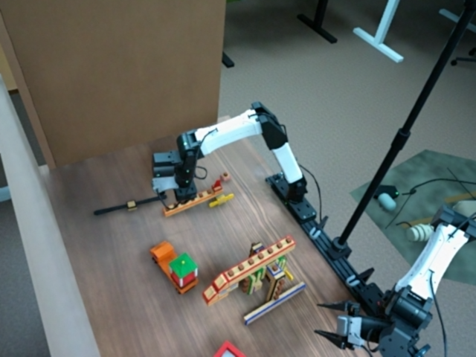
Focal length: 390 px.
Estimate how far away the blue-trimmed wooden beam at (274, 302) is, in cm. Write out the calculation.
Physical span: about 22.7 cm
Endpoints: (243, 322), (304, 284)
Apparent span = sqrt((304 - 243)^2 + (322 - 284)^2) = 72 px
Depth = focal length * physical span / apparent span = 390 * 22.7 / 72 = 123.0 cm
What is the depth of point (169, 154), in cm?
111.7
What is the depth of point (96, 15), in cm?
116.3
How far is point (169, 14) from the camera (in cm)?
127.8
